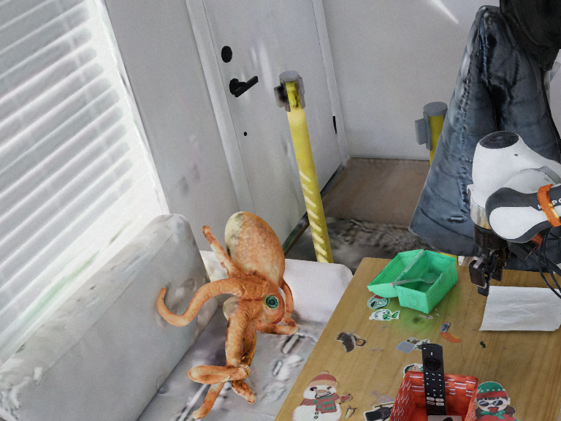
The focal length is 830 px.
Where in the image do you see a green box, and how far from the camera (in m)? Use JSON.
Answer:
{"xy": [426, 259], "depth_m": 1.868}

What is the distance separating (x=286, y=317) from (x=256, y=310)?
0.21 metres

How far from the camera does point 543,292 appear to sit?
68.79 inches

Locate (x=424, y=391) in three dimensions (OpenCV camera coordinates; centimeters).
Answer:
(26.4, 33.3, 152.3)

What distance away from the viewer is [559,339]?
5.352 ft

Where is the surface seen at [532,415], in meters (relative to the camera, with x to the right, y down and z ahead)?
(0.451, 0.367, 1.483)

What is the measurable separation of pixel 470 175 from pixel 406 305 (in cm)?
43.7

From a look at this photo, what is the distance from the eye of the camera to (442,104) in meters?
2.46

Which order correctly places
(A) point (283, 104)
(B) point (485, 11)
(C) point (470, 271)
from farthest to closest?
(A) point (283, 104), (B) point (485, 11), (C) point (470, 271)

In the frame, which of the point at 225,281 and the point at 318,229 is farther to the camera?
the point at 318,229

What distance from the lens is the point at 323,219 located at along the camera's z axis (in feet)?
10.51

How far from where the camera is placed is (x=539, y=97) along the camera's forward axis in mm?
2068

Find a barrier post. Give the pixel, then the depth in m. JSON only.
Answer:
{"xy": [294, 110], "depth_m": 2.954}

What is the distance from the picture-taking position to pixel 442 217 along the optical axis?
6.964 feet

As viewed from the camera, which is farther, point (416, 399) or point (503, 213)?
point (416, 399)

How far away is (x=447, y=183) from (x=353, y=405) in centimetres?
72.4

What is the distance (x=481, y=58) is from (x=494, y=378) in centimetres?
81.1

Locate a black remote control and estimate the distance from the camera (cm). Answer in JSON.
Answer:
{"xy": [429, 370], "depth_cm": 147.9}

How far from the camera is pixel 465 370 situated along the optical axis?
1.61 metres

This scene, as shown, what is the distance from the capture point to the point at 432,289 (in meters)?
1.76
